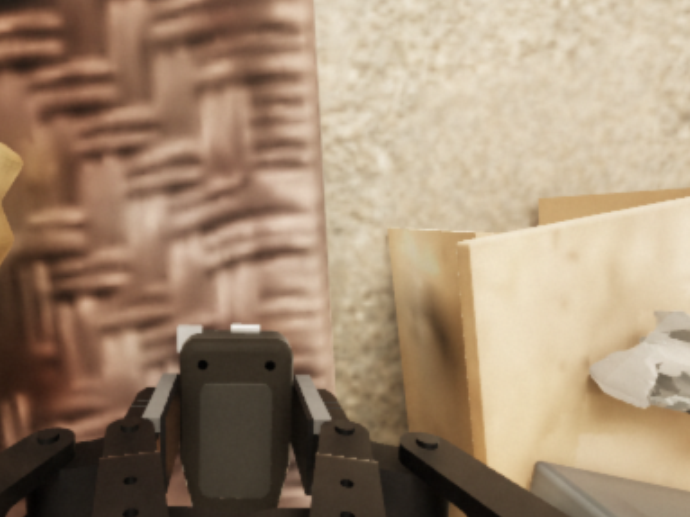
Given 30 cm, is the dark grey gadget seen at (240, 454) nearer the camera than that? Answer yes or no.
Yes.

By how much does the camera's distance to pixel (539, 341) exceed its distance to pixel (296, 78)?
21.8 cm.

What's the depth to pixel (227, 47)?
13.6 cm.

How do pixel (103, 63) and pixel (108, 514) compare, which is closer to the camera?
Pixel (108, 514).

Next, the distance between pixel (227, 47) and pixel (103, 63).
4.1 cm.

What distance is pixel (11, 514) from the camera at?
13.0 cm.

